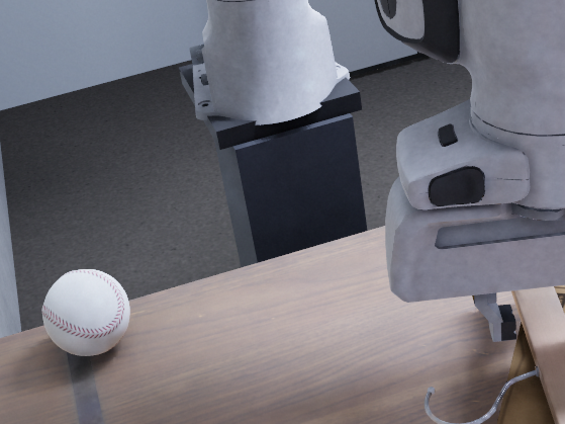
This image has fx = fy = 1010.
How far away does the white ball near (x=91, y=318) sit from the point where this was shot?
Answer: 31.7 inches
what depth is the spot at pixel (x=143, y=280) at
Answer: 97.2 inches
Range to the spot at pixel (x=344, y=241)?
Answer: 36.9 inches
